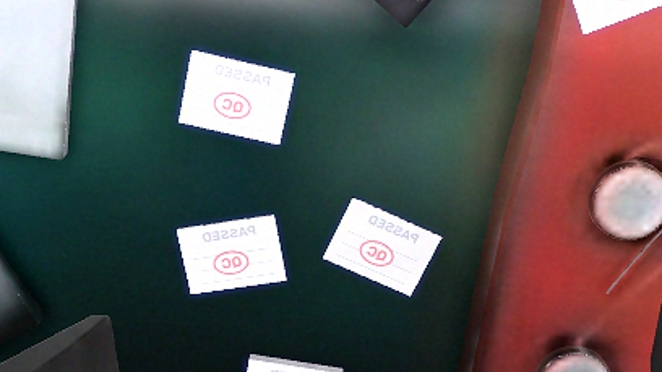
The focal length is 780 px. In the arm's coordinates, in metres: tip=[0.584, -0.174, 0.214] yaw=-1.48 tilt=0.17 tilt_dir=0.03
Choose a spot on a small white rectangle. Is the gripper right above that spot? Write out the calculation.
Small white rectangle: at (399, 257)
Where the gripper would land: (359, 89)
Gap right in the picture ≈ 0.019 m
Gap up in the picture ≈ -0.080 m
Picture right, in the arm's axes = (cos(yaw), sin(yaw)) = (cos(-1.48), sin(-1.48)) = (0.091, -0.996)
Picture up, in the arm's axes = (-sin(yaw), cos(yaw)) = (0.996, 0.091)
Move = gap right × picture right + gap up × picture up = 0.019 × (0.091, -0.996) + (-0.080) × (0.996, 0.091) = (-0.078, -0.026) m
Goal = tip + move = (0.584, -0.174) + (-0.078, -0.026) = (0.506, -0.200) m
Distance to move = √((-0.078)² + (-0.026)²) = 0.082 m
Lined up (within 0.02 m)? 0.082 ≥ 0.02, so no
